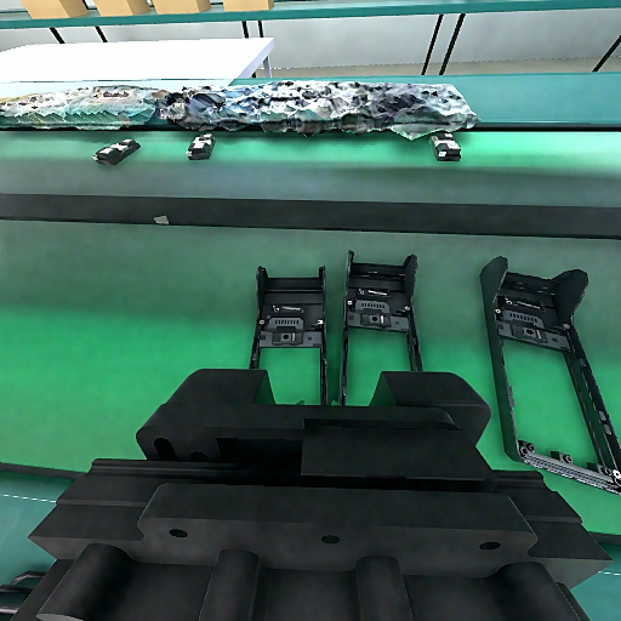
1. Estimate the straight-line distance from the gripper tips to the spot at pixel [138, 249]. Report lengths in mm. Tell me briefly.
313 mm from the fingertips.
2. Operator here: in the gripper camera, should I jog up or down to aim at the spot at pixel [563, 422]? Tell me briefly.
Move the hand down.
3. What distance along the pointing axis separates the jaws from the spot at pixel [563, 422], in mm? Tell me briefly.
Still 5 mm.
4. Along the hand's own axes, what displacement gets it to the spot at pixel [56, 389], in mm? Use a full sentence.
Move 241 mm to the left, 12 mm down and 20 mm forward.
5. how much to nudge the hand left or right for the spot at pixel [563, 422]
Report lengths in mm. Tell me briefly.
From here, 198 mm to the right.
